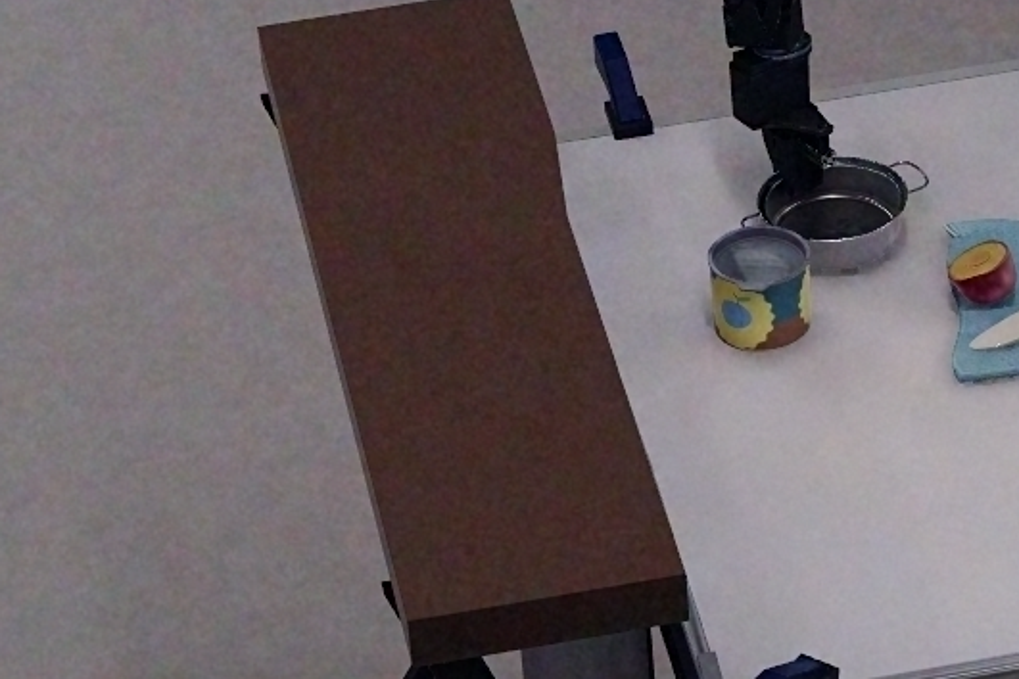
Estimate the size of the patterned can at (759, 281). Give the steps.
Actual size ≈ 8.5 cm
Edges: (758, 224), (761, 352)
Size in pixels = √((761 - 758)² + (352 - 224)²) = 128 px
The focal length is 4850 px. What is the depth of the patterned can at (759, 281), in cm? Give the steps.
Depth = focal length × actual size / size in pixels = 4850 × 8.5 / 128 = 322.1 cm
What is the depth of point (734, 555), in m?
2.94
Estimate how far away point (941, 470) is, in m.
3.00
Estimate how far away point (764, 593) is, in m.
2.91
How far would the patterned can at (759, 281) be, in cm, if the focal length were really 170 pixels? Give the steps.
Depth = focal length × actual size / size in pixels = 170 × 8.5 / 128 = 11.3 cm
